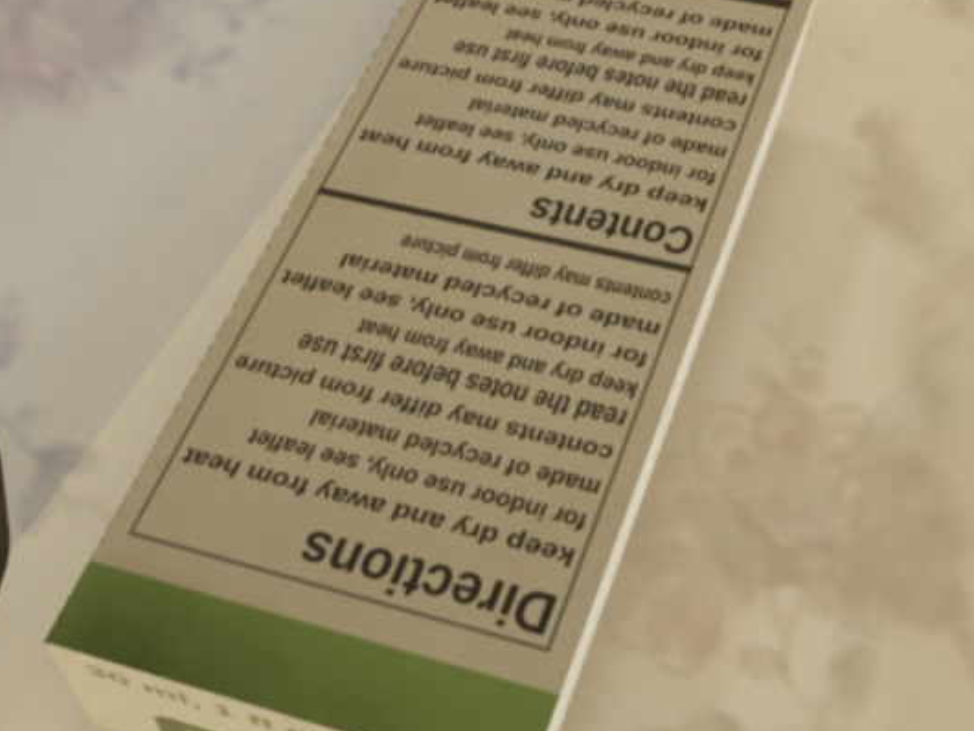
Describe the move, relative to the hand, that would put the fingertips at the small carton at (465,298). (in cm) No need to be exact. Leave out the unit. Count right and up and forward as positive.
-1, 0, 4
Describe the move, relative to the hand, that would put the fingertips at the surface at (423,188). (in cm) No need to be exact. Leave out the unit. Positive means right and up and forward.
-1, 1, 5
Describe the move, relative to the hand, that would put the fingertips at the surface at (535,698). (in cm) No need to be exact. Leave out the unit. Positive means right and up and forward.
0, -2, 1
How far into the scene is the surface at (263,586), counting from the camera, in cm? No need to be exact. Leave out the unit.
13
